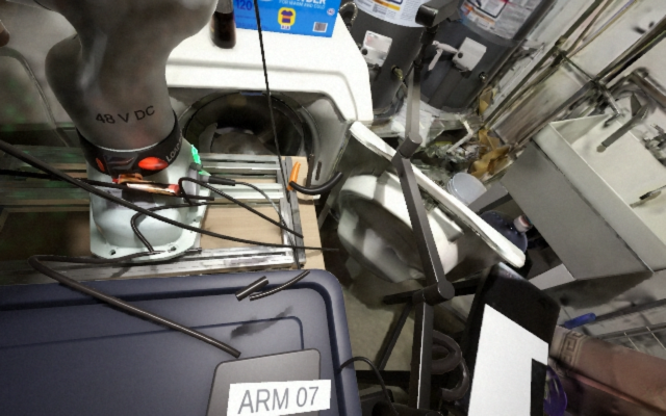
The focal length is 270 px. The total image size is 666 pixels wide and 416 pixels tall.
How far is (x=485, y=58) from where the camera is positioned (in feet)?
4.588

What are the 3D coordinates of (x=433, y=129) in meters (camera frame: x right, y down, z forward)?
(0.587, -0.460, 1.587)

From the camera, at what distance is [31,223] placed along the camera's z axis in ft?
1.450

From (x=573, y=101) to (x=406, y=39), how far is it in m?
0.929

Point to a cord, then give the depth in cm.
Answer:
[180, 328], 29.4 cm

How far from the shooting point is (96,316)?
11.31 inches

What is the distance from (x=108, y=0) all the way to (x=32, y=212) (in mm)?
439

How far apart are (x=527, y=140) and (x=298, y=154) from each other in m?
1.408

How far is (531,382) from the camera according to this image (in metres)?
0.700

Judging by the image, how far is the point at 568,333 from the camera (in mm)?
1264

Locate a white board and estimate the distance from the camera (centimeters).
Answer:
(501,343), 72.0 centimeters

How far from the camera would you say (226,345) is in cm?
30.0

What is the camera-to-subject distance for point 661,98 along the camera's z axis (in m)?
1.093

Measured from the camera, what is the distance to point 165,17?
0.740 ft

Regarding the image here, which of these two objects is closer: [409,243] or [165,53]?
[165,53]

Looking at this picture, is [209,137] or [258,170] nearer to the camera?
[258,170]

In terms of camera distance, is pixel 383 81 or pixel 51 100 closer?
pixel 51 100

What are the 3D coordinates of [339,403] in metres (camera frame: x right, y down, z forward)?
(0.008, 0.218, 0.303)

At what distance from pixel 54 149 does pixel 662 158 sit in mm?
1901
